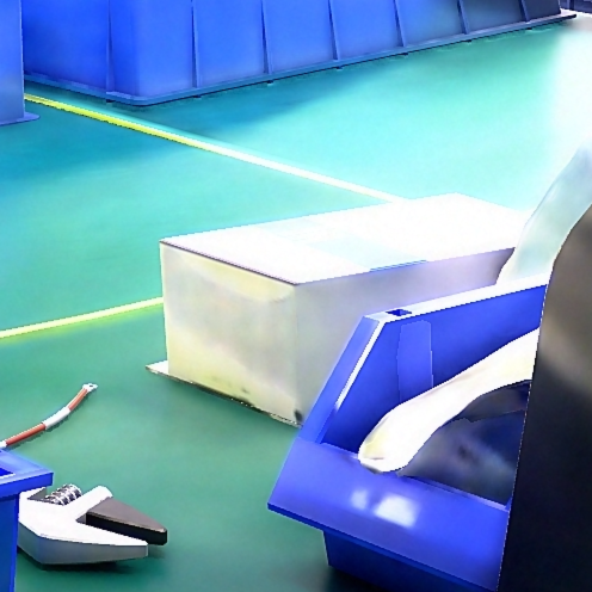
Operator: Tell me the distance from the camera to the point at [269, 285].
Robot: about 1.50 m
Operator: distance camera the silver adjustable wrench at [56, 524]
Robot: about 1.30 m
Operator: Give me the depth of the point at [154, 45].
Robot: about 2.33 m
Operator: the depth at the point at [589, 284]?
Robot: about 1.11 m
Operator: what is distance of the point at [45, 314] to the camera
Robot: about 1.73 m
Operator: i need the depth for the point at [80, 424]
Robot: about 1.51 m
Operator: what depth is the point at [204, 270] at
Robot: about 1.54 m
